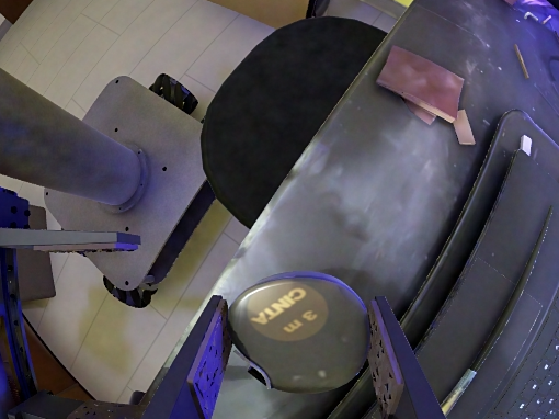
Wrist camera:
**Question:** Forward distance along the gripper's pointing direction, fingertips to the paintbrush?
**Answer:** About 9 mm.

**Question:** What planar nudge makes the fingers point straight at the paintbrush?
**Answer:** Right: 96 mm, down: 88 mm.

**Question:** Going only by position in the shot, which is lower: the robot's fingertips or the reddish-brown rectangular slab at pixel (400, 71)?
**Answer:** The robot's fingertips.

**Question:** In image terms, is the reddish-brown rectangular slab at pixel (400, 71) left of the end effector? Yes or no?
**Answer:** No.

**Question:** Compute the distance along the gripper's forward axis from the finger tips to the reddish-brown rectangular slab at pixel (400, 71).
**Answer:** About 137 mm.

